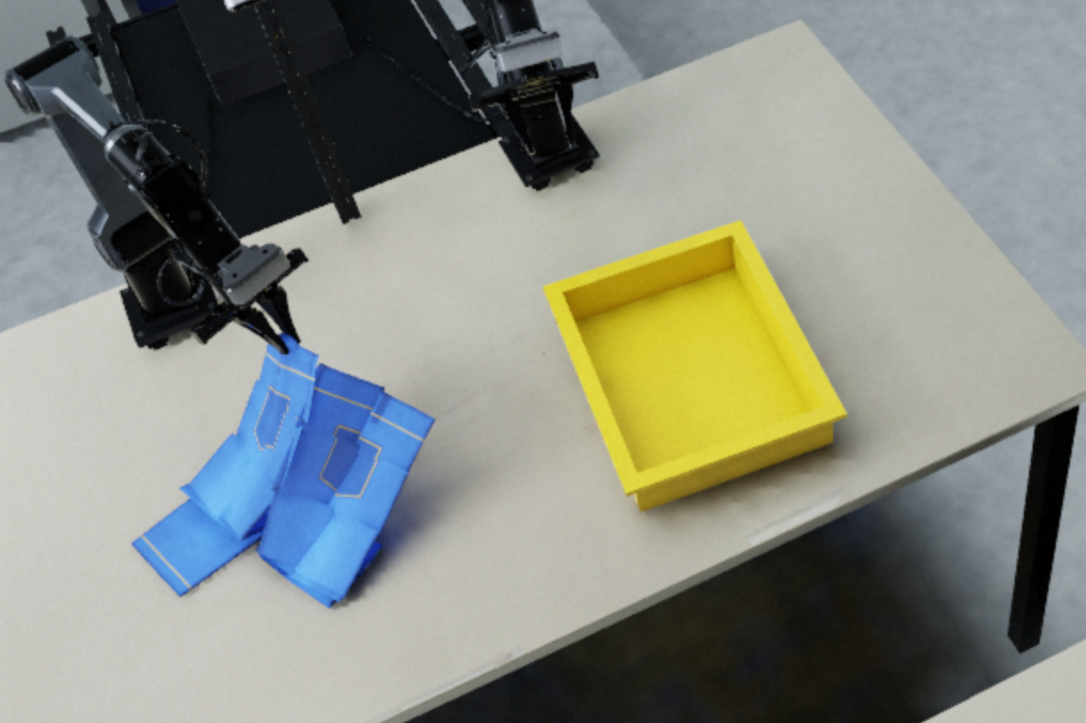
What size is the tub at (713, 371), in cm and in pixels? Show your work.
Real size: about 29.0 cm
Edge pixels: (589, 404), (795, 321)
Size in the image = sqrt((795 - 589)^2 + (404 - 321)^2) = 222 px
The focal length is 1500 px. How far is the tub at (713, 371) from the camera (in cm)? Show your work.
Distance from the camera = focal length * real size / size in the image = 1500 * 29.0 / 222 = 195.9 cm
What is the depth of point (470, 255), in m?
2.202
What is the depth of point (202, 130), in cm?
245.3
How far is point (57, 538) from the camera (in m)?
1.951
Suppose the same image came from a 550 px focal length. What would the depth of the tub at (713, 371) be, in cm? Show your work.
Distance from the camera = focal length * real size / size in the image = 550 * 29.0 / 222 = 71.8 cm
